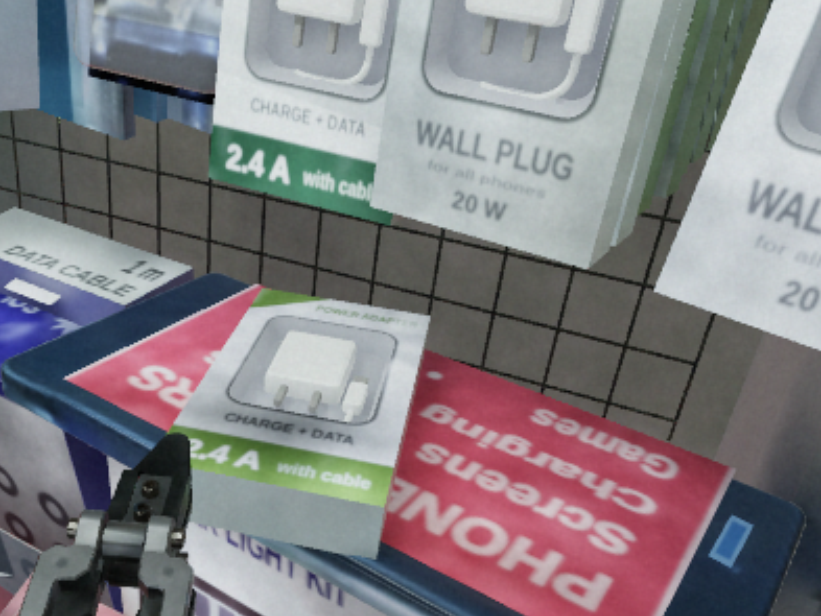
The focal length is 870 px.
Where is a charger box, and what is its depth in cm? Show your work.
Position in the image: (295, 449)
Endpoints: (192, 394), (404, 439)
Size in pixels = sqrt((404 - 192)**2 + (439 - 394)**2) = 217 px
Real size ~ 9.3 cm
Depth = focal length * real size / size in pixels = 870 * 9.3 / 217 = 37.3 cm
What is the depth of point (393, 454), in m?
0.349
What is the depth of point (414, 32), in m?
0.316
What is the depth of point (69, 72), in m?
0.515
